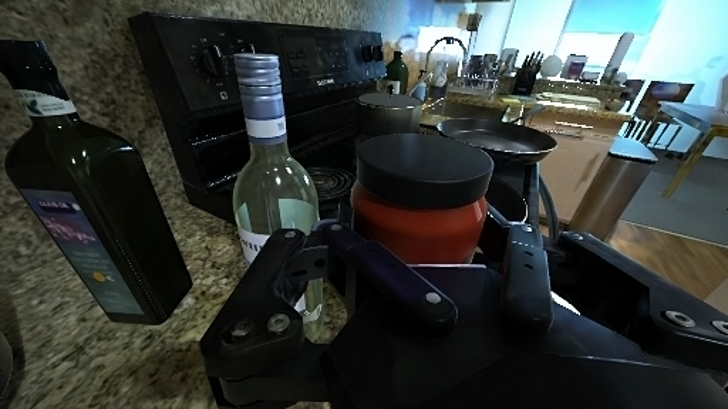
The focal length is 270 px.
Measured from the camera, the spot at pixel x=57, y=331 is 32.9 centimeters away.
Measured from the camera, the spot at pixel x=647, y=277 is 9.0 centimeters away.
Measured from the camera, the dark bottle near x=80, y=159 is 23.4 centimeters away.
